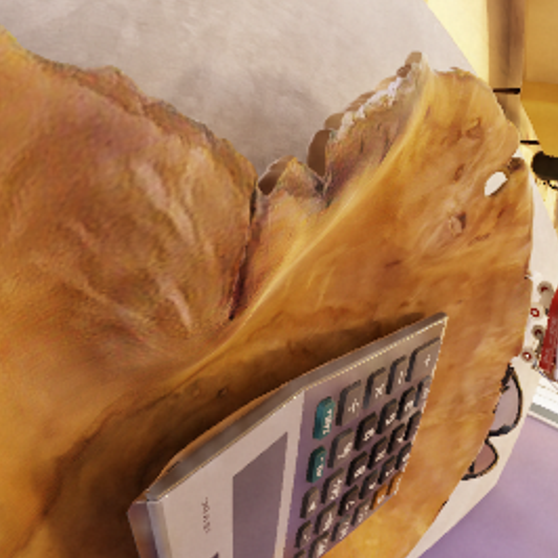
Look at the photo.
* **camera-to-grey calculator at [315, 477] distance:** 114mm
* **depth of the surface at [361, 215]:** 113mm
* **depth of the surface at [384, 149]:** 80mm
